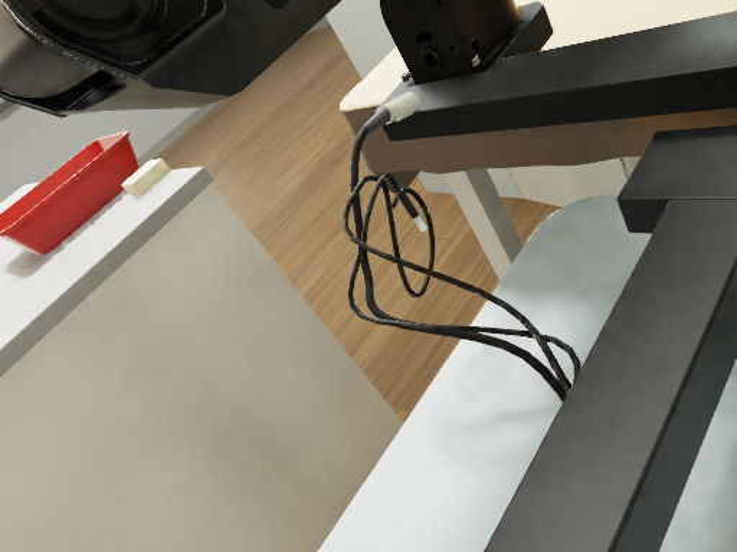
Prompt: Work out how far the small cream block near x=153, y=173 is from the camera's viewpoint. Use millimetres. Number only.
Response: 897

Prompt: I need to know if the spot at x=49, y=289 is closer than 1000 millimetres to the camera.
Response: Yes

Prompt: Depth to the red rectangular container near x=84, y=184, please. Use millimetres. Number only.
Response: 933

Prompt: please estimate depth for the spot at x=267, y=352
Use millimetres. Number only.
Response: 946

Prompt: depth from camera for the spot at x=131, y=426
Use millimetres. Number only.
Response: 812

Prompt: In this picture, how far from the camera is the spot at x=265, y=528, in millimetres? Number only.
Response: 979

